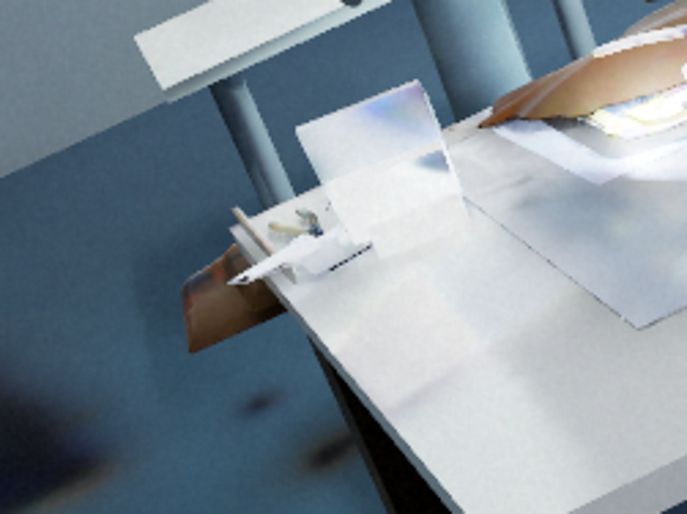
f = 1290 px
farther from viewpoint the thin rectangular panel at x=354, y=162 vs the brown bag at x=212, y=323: The brown bag
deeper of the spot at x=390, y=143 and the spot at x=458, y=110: The spot at x=458, y=110
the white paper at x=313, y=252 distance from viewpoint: 1.75 m
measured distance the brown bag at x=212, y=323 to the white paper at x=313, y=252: 0.37 m
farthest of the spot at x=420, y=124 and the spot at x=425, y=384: The spot at x=420, y=124
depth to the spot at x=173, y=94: 3.36 m
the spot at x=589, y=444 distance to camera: 1.14 m
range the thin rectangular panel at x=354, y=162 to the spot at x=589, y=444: 0.62 m
